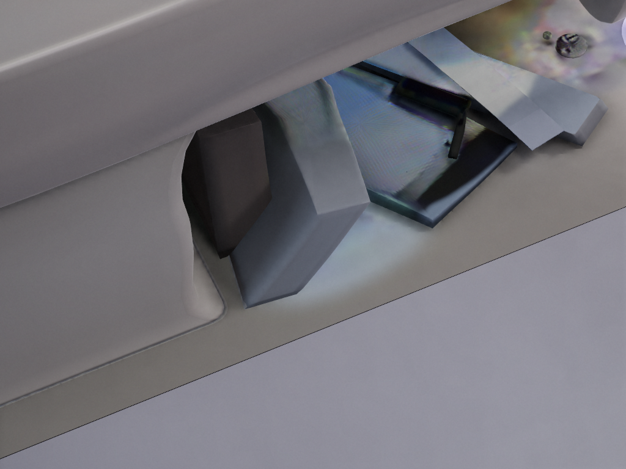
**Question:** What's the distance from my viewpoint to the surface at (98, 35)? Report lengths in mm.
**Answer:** 574 millimetres

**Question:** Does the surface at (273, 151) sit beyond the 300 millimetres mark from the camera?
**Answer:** yes

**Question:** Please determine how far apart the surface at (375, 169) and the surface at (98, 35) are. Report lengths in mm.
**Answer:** 249 millimetres

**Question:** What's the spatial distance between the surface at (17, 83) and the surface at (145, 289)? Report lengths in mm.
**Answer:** 167 millimetres

